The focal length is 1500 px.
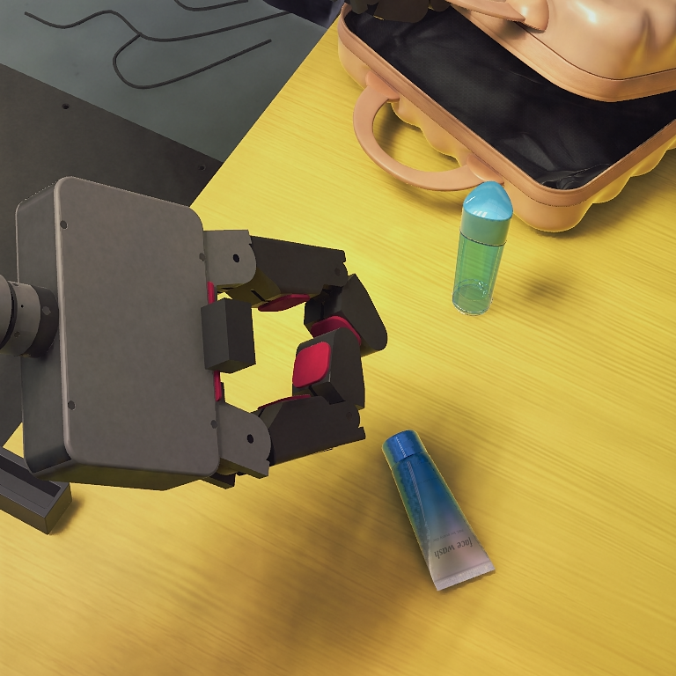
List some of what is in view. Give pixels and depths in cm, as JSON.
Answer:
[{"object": "blue green bottle", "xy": [473, 290], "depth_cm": 127.2}]

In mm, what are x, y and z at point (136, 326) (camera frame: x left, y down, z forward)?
(120, -7, 900)

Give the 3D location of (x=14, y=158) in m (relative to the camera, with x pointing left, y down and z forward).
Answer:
(0.391, -0.216, 1.819)

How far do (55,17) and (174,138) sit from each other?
0.34 m

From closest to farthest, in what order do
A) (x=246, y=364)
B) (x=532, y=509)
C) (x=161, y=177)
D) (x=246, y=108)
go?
(x=246, y=364) < (x=532, y=509) < (x=161, y=177) < (x=246, y=108)

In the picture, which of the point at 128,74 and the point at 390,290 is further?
the point at 128,74

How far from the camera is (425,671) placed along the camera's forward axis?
1120 mm

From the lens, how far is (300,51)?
2.51 metres

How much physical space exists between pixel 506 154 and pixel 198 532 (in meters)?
0.47

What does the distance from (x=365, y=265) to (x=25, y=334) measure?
0.53 metres

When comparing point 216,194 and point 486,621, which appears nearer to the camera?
point 486,621

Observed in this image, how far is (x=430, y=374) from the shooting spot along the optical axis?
49.93 inches

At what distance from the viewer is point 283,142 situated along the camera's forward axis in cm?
141.0

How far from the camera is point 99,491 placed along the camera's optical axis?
119.6 cm

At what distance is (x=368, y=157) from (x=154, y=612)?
0.49 meters

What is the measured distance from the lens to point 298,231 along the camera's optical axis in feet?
4.43

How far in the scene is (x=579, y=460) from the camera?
1225 mm

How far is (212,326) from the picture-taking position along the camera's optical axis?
931mm
